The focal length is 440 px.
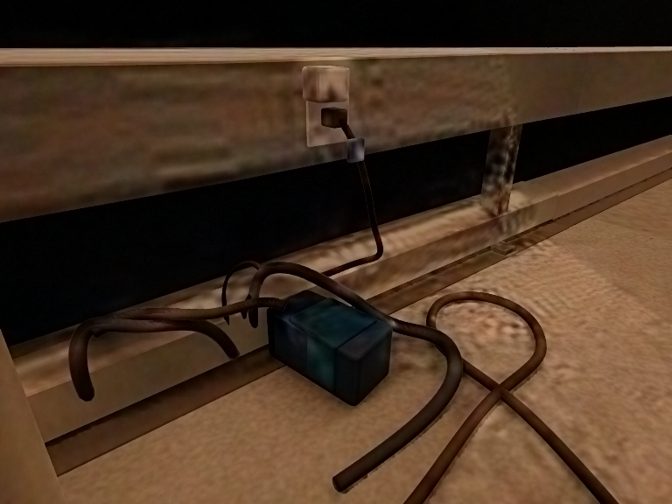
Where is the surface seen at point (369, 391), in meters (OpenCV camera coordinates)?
(0.040, 0.167, 0.531)

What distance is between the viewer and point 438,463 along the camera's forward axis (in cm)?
43.0

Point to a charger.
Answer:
(303, 333)

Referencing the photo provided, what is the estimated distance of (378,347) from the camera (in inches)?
20.30

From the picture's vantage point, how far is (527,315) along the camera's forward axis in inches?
26.28

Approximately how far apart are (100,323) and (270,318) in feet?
0.642

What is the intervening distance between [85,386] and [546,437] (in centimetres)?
47.9

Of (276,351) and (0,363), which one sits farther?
(276,351)

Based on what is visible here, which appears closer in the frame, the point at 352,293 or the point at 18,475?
the point at 18,475

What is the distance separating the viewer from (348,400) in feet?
1.682

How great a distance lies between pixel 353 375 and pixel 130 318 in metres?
0.243

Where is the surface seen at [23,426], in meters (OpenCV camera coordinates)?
(-0.065, 0.036, 0.092)

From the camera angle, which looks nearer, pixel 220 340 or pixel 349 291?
pixel 220 340

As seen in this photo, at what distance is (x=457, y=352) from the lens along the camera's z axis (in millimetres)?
564

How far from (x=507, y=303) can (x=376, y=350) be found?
11.54 inches

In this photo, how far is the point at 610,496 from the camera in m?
0.399

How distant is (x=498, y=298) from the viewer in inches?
28.00

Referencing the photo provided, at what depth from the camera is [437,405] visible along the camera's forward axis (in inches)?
19.56
